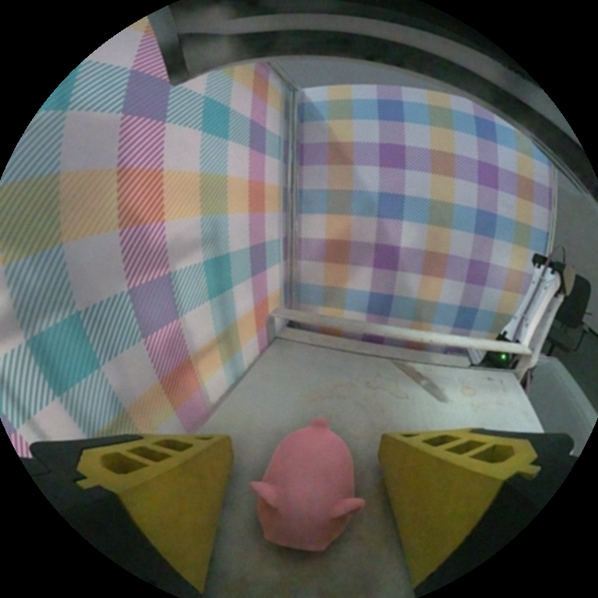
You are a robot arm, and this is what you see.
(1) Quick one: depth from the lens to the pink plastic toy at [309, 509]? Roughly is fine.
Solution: Approximately 4 cm.
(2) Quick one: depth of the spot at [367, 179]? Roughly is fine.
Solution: Approximately 63 cm.
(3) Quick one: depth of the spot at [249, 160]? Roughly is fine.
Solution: Approximately 48 cm.
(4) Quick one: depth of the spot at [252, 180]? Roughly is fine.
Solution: Approximately 51 cm.
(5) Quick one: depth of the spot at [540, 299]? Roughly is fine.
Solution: Approximately 25 cm.
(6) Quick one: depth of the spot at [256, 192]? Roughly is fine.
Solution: Approximately 54 cm.
